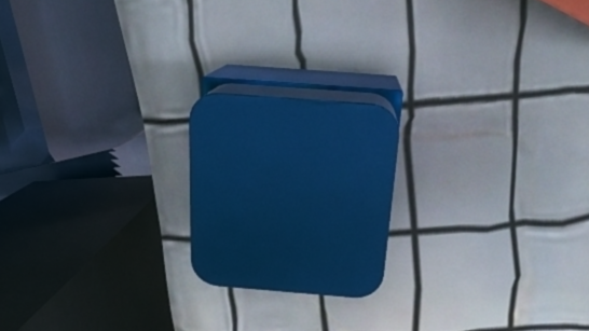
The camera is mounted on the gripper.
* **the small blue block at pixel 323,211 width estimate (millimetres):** 58
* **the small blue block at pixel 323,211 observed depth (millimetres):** 188
